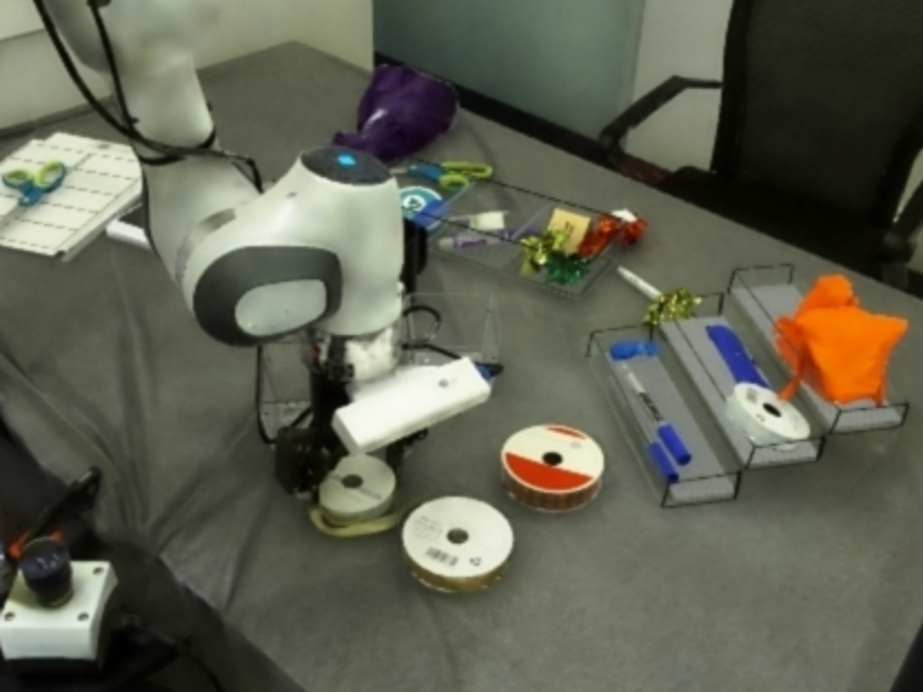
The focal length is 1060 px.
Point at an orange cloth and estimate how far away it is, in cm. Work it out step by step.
Location: (833, 344)
Edge pixels: (785, 335), (896, 343)
Apparent size = √((896 − 785)² + (343 − 335)²) = 111 px
Real size ≈ 10.9 cm
Distance from the camera = focal length × real size / apparent size = 1060 × 10.9 / 111 = 104.1 cm
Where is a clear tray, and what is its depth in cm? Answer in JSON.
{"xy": [768, 302], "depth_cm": 115.4}
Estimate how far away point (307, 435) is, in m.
0.927
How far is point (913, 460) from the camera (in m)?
1.079
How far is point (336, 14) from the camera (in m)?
1.976
